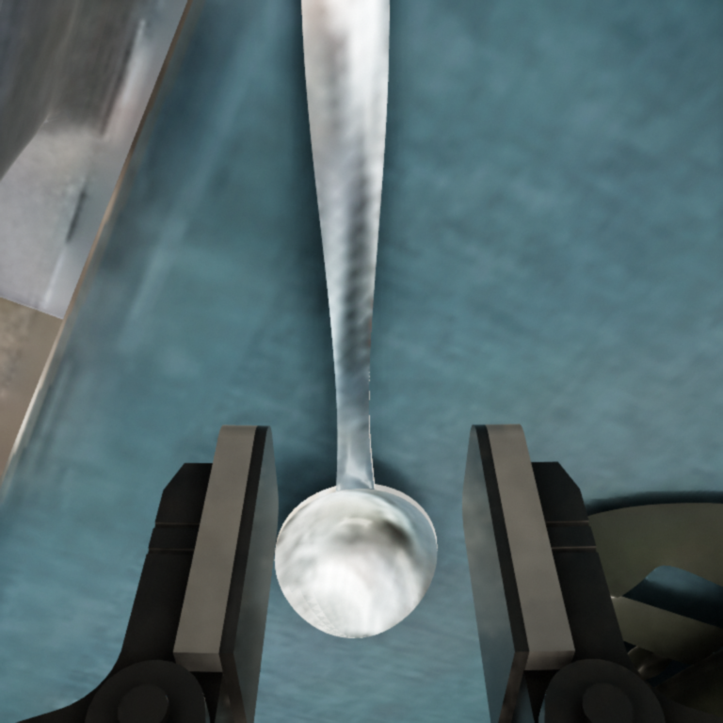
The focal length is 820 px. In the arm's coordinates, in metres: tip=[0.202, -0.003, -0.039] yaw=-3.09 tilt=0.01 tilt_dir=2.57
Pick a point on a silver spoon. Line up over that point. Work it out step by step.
Silver spoon: at (358, 547)
Where the gripper would land: (366, 318)
Gap right in the image: about -0.002 m
Gap up in the image: about -0.078 m
Image right, in the arm's axes = (cos(yaw), sin(yaw)) = (cos(-3.09), sin(-3.09)) = (-0.999, -0.052)
Image up, in the arm's axes = (-sin(yaw), cos(yaw)) = (0.052, -0.999)
Move = gap right * image right + gap up * image up = -0.002 * (-0.999, -0.052) + (-0.078) * (0.052, -0.999) = (-0.002, 0.078) m
Goal = tip + move = (0.202, -0.003) + (-0.002, 0.078) = (0.200, 0.075) m
Distance to move = sqrt((-0.002)^2 + 0.078^2) = 0.078 m
Lined up already (within 0.02 m)? 0.078 >= 0.02, so no
